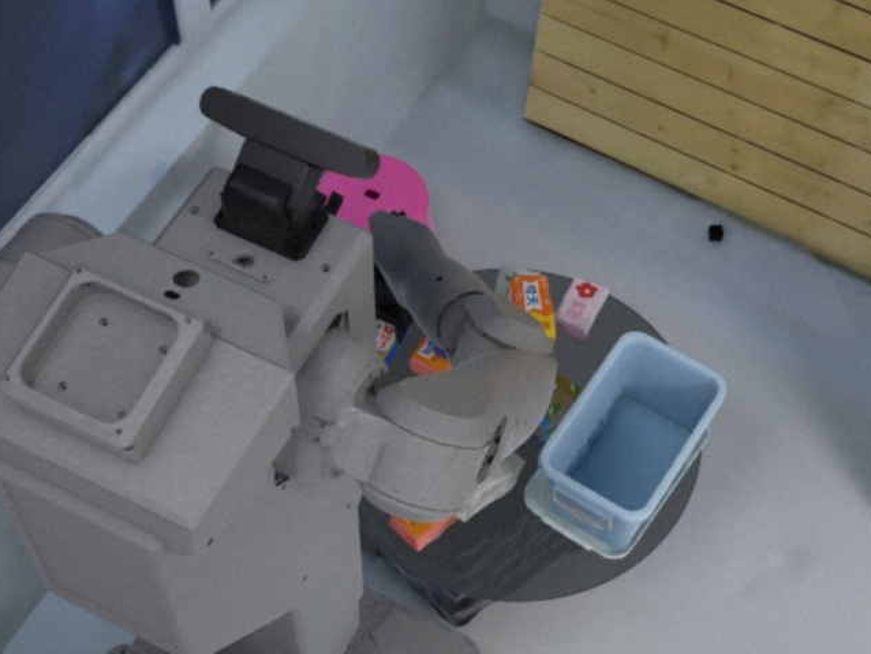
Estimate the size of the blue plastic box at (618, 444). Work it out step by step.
True size ≈ 30.5 cm
Opposite edges: (569, 522), (678, 352)
Size in the image = √((678 − 569)² + (522 − 352)²) = 202 px
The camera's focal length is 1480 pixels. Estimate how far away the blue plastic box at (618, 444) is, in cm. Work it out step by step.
Depth = focal length × true size ÷ size in the image = 1480 × 30.5 ÷ 202 = 223.5 cm
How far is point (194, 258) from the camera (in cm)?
141.2
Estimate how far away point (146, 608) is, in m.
1.407
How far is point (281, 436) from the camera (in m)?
1.290
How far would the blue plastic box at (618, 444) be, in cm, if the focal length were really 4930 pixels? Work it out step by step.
Depth = focal length × true size ÷ size in the image = 4930 × 30.5 ÷ 202 = 744.4 cm
